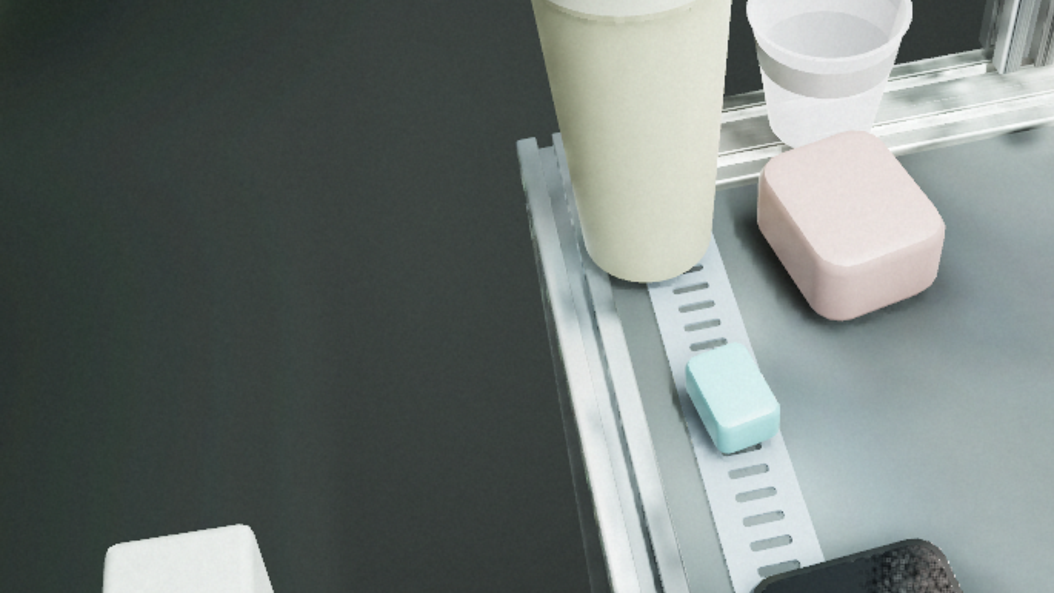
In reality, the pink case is 6.8 centimeters wide.
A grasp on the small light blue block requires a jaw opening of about 3.0 centimeters.
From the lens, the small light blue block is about 51.1 centimeters away.
